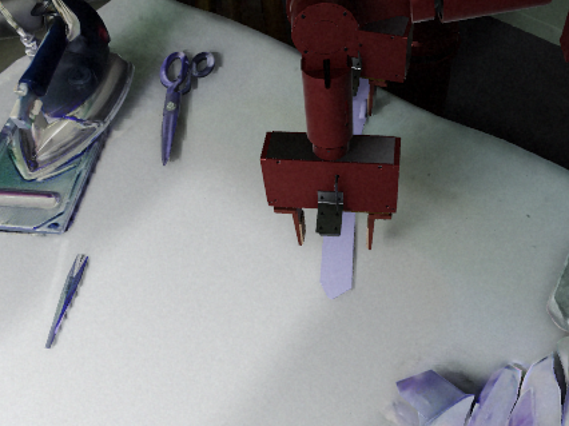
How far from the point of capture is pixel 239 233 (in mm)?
803

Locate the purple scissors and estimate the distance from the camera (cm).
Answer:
[168,132], 90.3 cm

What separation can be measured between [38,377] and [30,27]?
1.150m

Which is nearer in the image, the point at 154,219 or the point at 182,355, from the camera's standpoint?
the point at 182,355

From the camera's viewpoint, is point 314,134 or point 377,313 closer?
point 314,134

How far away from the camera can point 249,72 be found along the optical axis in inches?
38.88

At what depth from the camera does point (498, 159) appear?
0.840 meters

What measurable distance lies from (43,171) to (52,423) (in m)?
0.363

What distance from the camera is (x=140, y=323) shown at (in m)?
0.737

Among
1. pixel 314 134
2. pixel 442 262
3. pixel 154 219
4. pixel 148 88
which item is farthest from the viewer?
pixel 148 88

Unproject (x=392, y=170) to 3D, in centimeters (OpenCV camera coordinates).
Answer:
(10.8, -4.3, 62.7)

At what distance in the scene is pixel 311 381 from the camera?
26.62 inches

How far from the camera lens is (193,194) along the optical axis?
2.781 feet

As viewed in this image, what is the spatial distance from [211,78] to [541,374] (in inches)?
25.04

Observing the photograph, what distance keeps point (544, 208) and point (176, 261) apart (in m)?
0.466

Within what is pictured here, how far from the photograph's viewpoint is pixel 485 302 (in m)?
0.714

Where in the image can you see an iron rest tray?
(46, 192)

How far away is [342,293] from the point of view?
0.734 m

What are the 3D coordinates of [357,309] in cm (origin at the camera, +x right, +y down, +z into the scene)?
(8.4, 11.1, 72.3)
